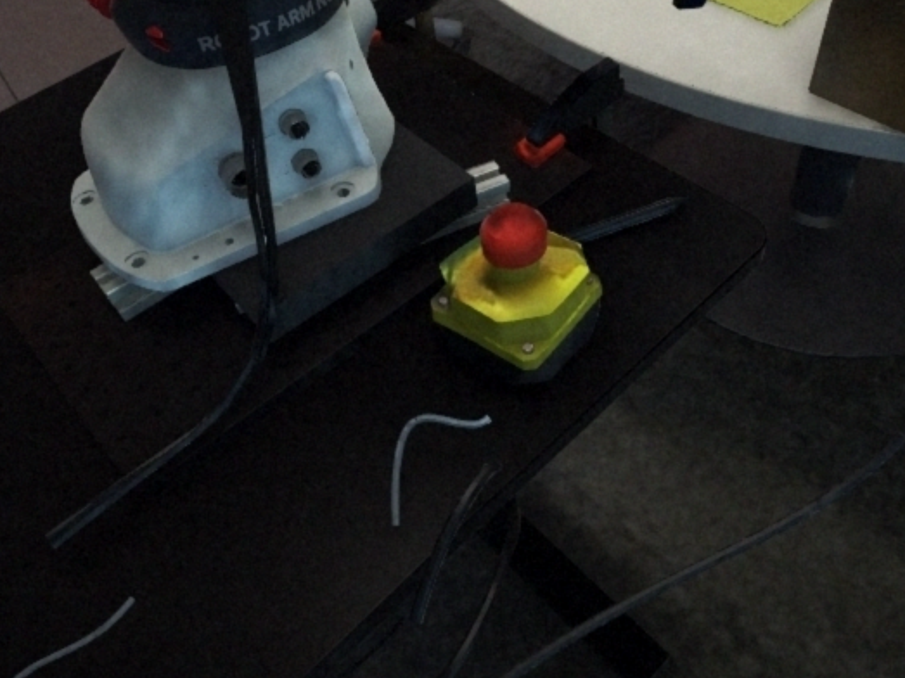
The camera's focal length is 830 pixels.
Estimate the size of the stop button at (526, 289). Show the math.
Actual span ≈ 10.2 cm
Edge pixels: (460, 358), (574, 240)
Span in pixels = √((574 - 460)² + (358 - 240)²) = 164 px
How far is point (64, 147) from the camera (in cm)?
70.4
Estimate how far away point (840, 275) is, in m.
1.490
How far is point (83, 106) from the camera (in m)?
0.740
